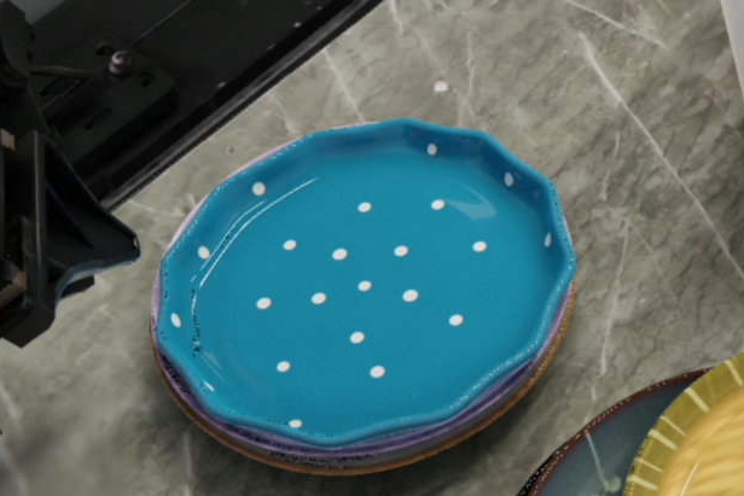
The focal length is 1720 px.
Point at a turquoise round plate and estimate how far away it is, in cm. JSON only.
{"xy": [377, 315], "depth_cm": 79.9}
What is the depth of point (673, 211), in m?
0.861
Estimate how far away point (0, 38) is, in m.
0.796
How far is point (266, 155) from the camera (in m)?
0.863
